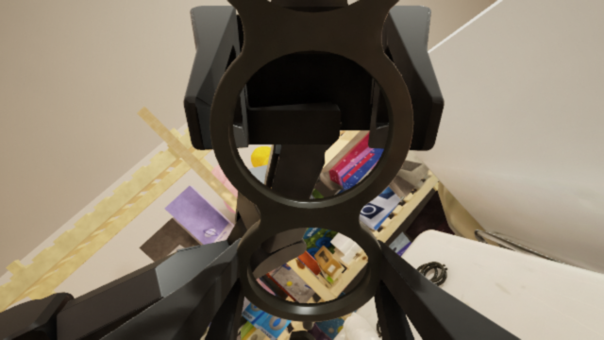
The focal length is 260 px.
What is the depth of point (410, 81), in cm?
8.2
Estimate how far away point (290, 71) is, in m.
0.15
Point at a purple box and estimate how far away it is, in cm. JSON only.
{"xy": [191, 201], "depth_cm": 102.4}
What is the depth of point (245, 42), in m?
0.06
